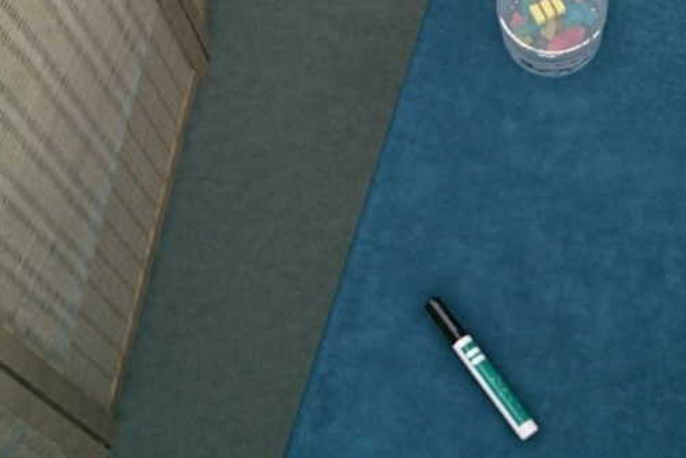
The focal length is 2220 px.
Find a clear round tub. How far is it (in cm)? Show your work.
Location: (542, 17)
Opposite edges: (498, 14), (607, 14)
Size in the image = 607 − 498 = 109 px
Real size ≈ 9.5 cm
Depth = focal length × real size ÷ size in the image = 2220 × 9.5 ÷ 109 = 193.5 cm
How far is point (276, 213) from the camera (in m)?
2.821
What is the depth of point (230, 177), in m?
2.839
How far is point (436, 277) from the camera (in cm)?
196.3
